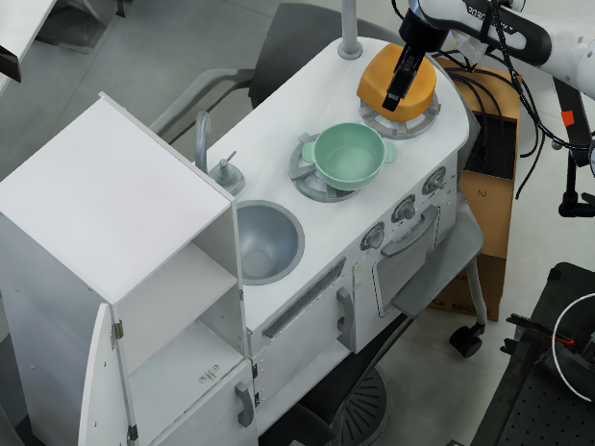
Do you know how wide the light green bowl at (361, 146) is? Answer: Approximately 0.4 ft.
